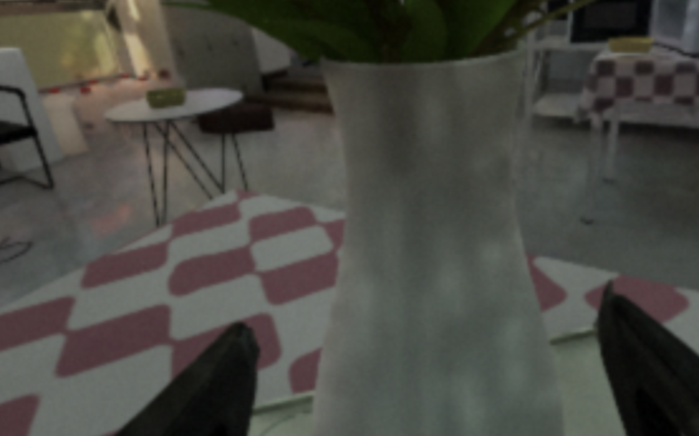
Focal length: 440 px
Operator: which is deeper the round side table at column 220, row 99 or pixel column 344, row 3
[A] pixel column 344, row 3 [B] the round side table at column 220, row 99
Robot: B
Operator: Less than 20 centimeters from the camera: is that where the white vase at column 480, row 391 is?
[A] Yes [B] No
Robot: A
Operator: Relative to pixel column 182, row 427, how far back does pixel column 104, row 396 sit?
[A] 70.8 centimeters [B] 152.8 centimeters [C] 32.8 centimeters
Robot: C
Operator: Is pixel column 455, row 157 located more distant from the camera compared to pixel column 311, row 291?
[A] No [B] Yes
Robot: A
Operator: closer to camera: pixel column 397, row 225 or pixel column 680, row 268?
[A] pixel column 397, row 225 [B] pixel column 680, row 268
Robot: A
Operator: Distance of pixel column 680, row 268 relative to the round side table at column 220, row 99?
[A] 124.8 centimeters [B] 197.3 centimeters [C] 78.9 centimeters
Robot: B
